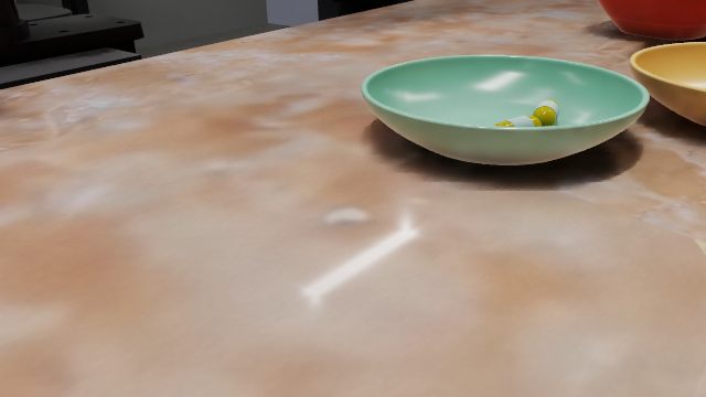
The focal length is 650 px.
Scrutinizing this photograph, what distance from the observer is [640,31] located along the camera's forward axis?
0.40 meters

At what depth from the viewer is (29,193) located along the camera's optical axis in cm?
20.3

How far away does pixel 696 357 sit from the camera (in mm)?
125

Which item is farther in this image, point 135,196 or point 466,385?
point 135,196

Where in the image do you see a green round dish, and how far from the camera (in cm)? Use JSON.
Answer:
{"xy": [474, 100], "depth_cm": 26.9}

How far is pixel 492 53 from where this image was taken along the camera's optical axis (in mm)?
371

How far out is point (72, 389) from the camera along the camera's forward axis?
0.396 feet

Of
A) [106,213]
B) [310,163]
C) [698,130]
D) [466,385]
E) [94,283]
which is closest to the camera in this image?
[466,385]

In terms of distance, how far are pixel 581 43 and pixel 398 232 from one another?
0.884ft

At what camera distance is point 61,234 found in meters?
0.18

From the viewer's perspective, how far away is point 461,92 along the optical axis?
27.2 centimetres

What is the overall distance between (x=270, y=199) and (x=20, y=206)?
0.07 meters

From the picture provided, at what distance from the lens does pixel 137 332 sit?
0.447ft

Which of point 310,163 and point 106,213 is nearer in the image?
point 106,213

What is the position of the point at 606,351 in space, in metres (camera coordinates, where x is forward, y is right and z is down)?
(0.128, 0.049, 0.030)

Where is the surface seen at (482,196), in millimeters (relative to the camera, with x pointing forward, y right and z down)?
(194, 39, 0)

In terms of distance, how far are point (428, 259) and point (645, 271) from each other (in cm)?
5.1

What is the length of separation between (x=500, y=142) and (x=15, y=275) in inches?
5.31
